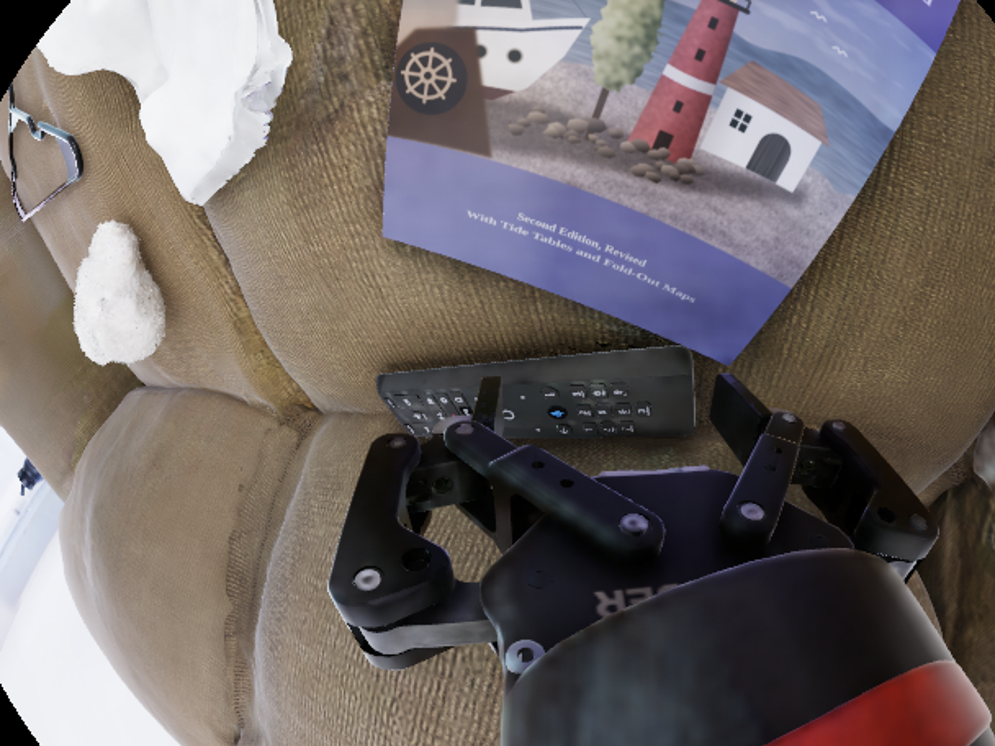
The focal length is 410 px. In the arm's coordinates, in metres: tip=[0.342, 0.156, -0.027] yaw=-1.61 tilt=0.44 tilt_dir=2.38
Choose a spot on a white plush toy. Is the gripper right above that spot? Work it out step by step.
White plush toy: at (110, 303)
Going straight down, the gripper lands at: (612, 353)
Offset right in the image ≈ -0.355 m
Offset up in the image ≈ 0.037 m
Image right, in the arm's axes = (cos(yaw), sin(yaw)) = (cos(-1.61), sin(-1.61)) = (-0.039, -0.999)
Image up, in the arm's axes = (-sin(yaw), cos(yaw)) = (0.999, -0.039)
Move = offset right × image right + offset up × image up = -0.355 × (-0.039, -0.999) + 0.037 × (0.999, -0.039) = (0.051, 0.353) m
New position = tip + move = (0.342, 0.156) + (0.051, 0.353) = (0.393, 0.509) m
Distance to move = √(0.051² + 0.353²) = 0.357 m
Lined up (within 0.02 m)? 0.357 ≥ 0.02, so no
